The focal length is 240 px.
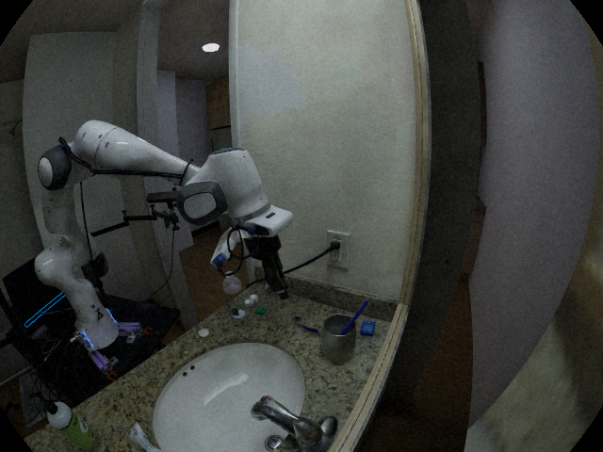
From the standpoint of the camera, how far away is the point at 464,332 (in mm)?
1471

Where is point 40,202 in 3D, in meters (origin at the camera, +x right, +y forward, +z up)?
(-1.857, 0.983, 0.164)

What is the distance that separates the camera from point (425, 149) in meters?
0.424

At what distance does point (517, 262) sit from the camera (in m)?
0.914

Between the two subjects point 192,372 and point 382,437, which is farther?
point 382,437

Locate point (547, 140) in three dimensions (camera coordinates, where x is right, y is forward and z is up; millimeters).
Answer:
(1065, 605, 368)

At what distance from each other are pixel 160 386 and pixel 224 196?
1.673ft

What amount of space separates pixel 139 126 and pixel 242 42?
92.6cm

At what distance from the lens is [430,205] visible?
728mm

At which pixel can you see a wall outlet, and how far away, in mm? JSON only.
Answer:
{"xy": [341, 254], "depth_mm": 696}

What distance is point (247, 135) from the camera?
74.8cm

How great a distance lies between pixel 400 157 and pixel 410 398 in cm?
135.6

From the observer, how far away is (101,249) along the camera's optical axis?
148.5 cm

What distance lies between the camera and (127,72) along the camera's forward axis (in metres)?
1.100

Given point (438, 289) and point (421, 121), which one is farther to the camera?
point (438, 289)

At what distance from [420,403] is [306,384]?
1.087m

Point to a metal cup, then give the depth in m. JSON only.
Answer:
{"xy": [339, 352], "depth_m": 0.512}

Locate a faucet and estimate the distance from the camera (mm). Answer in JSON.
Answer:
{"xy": [306, 432], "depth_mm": 291}

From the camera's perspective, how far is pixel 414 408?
3.275 ft

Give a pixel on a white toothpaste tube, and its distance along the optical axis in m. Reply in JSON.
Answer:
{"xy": [139, 440], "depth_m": 0.268}

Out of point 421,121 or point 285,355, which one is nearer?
point 421,121
